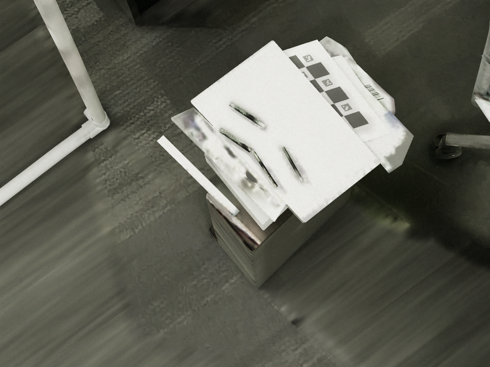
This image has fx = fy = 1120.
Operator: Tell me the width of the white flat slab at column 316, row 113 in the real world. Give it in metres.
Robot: 0.34
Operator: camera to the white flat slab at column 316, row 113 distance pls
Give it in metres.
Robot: 2.07
